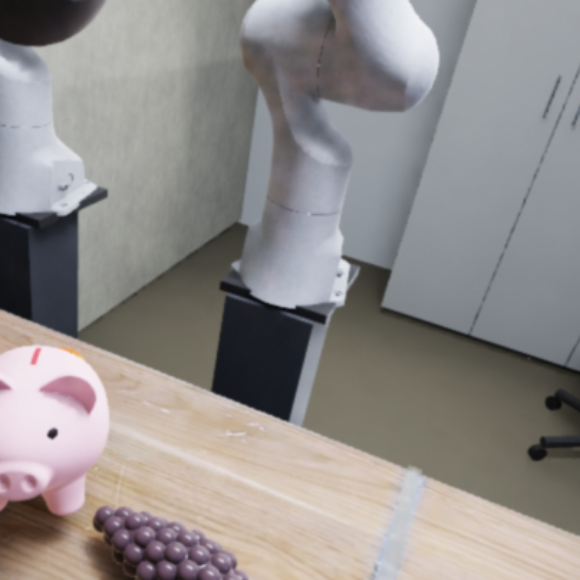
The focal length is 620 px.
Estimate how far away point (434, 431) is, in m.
2.176
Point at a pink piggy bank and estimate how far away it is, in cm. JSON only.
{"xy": [32, 419], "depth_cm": 45.1}
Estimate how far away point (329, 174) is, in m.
0.822
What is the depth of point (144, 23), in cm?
207.2
